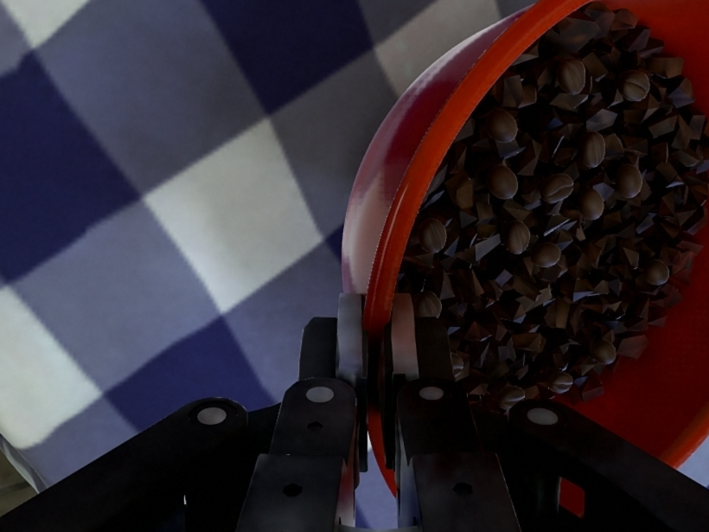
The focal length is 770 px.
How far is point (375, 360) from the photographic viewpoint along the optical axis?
0.159 meters

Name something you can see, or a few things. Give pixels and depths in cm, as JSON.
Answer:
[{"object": "coffee bean", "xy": [593, 149], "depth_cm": 20.1}]

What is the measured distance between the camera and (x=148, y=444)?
0.121 metres

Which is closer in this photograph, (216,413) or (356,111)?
(216,413)

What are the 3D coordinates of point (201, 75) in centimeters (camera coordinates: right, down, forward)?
(-4.0, -5.0, 20.3)

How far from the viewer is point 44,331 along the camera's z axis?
0.209 metres

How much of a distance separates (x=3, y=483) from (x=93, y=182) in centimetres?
97.4

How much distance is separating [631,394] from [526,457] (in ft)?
0.481

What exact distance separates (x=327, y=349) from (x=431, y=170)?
0.041m

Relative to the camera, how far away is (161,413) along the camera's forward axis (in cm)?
23.6

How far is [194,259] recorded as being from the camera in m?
0.222

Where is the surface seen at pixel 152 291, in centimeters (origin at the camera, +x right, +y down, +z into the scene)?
(-5.7, 0.7, 22.0)

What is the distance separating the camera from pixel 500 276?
217 millimetres

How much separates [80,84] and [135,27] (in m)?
0.020

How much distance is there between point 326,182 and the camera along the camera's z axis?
9.15 inches

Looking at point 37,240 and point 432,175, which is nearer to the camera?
point 432,175

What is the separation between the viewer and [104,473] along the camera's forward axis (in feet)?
0.375

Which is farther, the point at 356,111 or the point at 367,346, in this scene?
the point at 356,111
